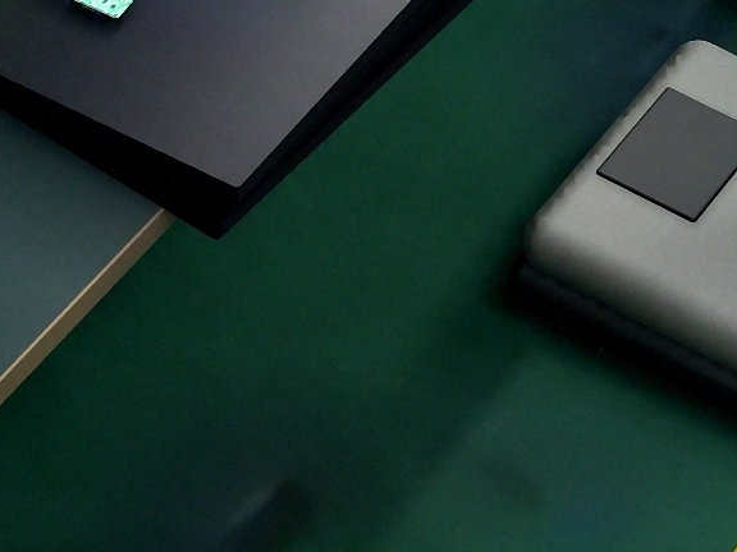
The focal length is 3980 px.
**Question:** how far is it the long black slab at (410,44) to the surface at (115,359)
In feet, please. Reply in plain English.
**Answer:** Between the long black slab at (410,44) and the surface at (115,359), the distance is 2.8 feet.

**Question:** Camera-to-long black slab at (410,44) range? In feet, please. Reply in plain English.
**Answer:** Relative to the camera, the long black slab at (410,44) sits at a depth of 14.8 feet.

**Question:** If I'm looking through this camera, how far away is the surface at (457,533)? In feet, please. Reply in plain English.
**Answer:** From the look of it, the surface at (457,533) is 16.5 feet from the camera.

**Question:** Quick check: how far is the surface at (384,372) from the surface at (268,527)? In feet, please. Reply in plain English.
**Answer:** The estimated distance from the surface at (268,527) to the surface at (384,372) is 1.0 feet.

**Question:** What's the range from the camera to the surface at (268,527)? In feet, please. Reply in plain English.
**Answer:** The image puts the surface at (268,527) at a depth of 16.4 feet.

**Question:** Depth reading at the surface at (613,217)? In feet, please. Reply in plain English.
**Answer:** The distance between the lens and the surface at (613,217) is 17.0 feet.

